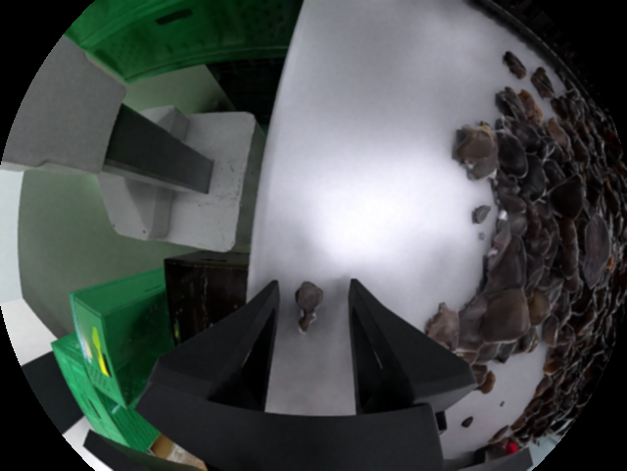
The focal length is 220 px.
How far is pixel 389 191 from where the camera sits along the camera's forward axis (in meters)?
0.122

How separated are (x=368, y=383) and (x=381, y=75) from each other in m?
0.181

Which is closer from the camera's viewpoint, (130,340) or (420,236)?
(420,236)

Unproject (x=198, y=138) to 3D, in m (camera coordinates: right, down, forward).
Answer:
(-0.420, -0.352, 0.680)

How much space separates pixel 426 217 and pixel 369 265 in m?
0.046

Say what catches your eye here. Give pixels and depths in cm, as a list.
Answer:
- wood ear mushroom (313, 299): 11.7 cm
- black crate (186, 287): 80.1 cm

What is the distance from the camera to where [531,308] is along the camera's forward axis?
0.324 ft

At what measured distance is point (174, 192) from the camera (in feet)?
2.268

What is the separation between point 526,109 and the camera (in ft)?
0.349

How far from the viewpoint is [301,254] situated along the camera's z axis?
0.124 meters

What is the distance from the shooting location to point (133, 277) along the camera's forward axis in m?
0.700

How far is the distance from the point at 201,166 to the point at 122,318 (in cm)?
72.0

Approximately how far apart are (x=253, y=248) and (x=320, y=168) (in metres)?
0.060

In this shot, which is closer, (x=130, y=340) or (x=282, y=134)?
(x=282, y=134)

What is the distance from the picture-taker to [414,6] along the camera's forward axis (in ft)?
0.379

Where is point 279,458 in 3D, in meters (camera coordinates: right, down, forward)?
(-0.007, 0.044, 0.027)

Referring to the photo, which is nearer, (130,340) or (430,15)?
(430,15)

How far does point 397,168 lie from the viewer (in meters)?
0.122
